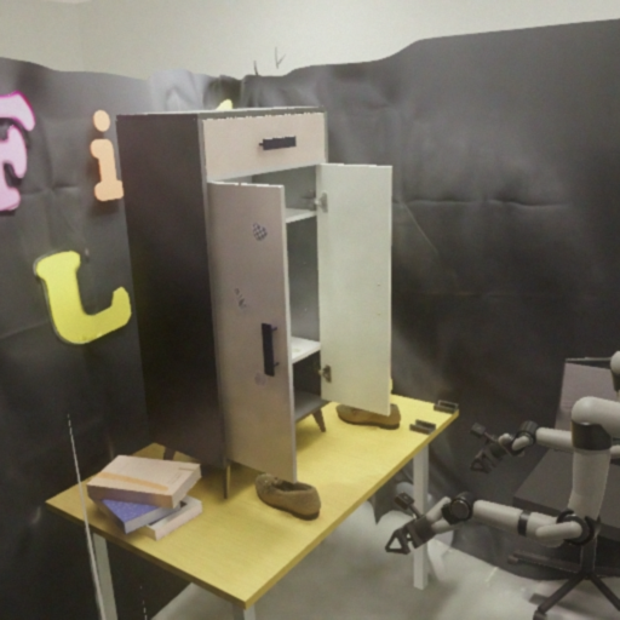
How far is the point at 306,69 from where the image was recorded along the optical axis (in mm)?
2945

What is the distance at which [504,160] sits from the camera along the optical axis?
8.847ft

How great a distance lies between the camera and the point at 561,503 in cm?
243.9

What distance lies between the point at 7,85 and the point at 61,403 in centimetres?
93.1

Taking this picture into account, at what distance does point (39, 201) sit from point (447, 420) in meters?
1.54

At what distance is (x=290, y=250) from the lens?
2335mm

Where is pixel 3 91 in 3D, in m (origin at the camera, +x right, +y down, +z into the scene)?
(-0.845, -0.602, 1.904)

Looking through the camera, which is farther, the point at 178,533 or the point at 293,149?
the point at 293,149

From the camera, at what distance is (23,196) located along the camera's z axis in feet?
6.48

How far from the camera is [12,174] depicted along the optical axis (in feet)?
6.36

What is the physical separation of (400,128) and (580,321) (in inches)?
42.61

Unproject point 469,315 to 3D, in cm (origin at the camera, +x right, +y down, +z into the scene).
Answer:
(68.2, 2.3, 296.0)

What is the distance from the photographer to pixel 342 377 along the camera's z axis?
2.31 meters

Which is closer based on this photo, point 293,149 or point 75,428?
point 293,149

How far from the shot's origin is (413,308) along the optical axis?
304.1 cm

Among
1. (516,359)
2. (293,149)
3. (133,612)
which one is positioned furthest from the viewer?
(516,359)

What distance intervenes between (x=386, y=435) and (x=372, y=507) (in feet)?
3.36
